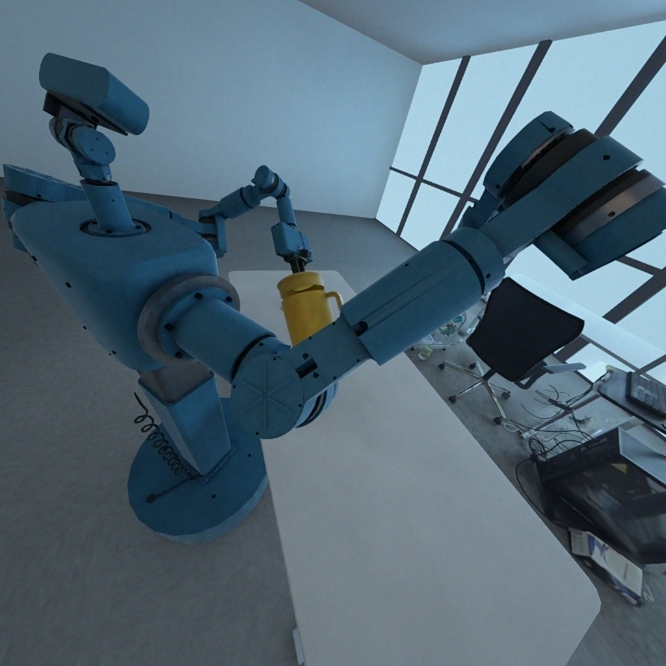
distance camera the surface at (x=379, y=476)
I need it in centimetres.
64.9 centimetres
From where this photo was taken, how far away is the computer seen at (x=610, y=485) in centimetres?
120.8 centimetres
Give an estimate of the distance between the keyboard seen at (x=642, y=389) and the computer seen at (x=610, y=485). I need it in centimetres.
56.6 centimetres
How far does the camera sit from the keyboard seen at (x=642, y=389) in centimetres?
107.5 centimetres
